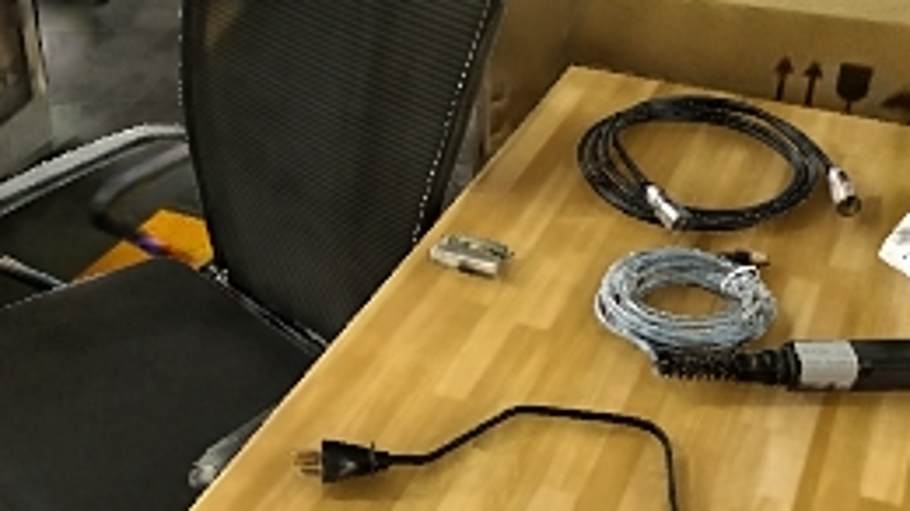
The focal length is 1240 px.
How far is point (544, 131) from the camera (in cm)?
128.7
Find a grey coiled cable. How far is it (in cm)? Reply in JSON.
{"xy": [684, 260], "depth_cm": 104.5}
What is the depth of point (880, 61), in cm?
132.7
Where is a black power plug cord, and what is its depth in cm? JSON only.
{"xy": [337, 456], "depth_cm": 82.3}
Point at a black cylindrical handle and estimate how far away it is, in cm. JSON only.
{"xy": [792, 372], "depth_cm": 91.3}
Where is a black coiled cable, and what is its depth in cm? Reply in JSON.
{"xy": [848, 204], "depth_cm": 115.5}
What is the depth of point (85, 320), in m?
1.41
